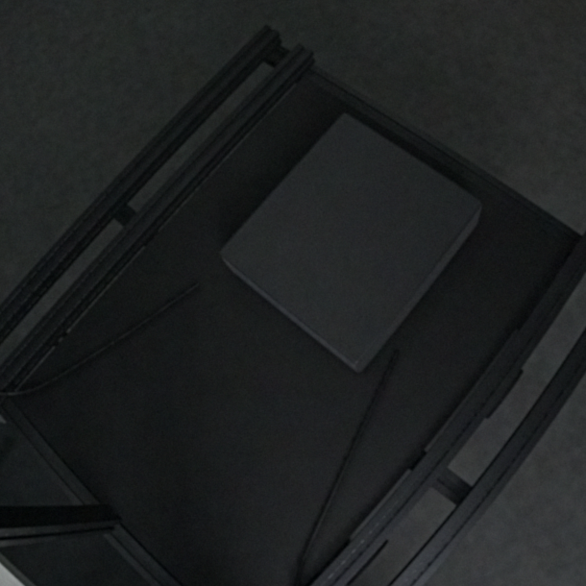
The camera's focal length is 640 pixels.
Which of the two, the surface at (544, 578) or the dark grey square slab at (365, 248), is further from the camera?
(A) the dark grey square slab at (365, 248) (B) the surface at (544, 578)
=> B
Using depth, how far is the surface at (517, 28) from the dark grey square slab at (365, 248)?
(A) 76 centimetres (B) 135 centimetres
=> B
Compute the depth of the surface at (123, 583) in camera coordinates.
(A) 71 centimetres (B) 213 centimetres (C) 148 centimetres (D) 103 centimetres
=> C
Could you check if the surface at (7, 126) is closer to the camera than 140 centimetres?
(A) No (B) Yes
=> A
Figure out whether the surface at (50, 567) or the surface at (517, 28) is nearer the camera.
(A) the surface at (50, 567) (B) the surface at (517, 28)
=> A
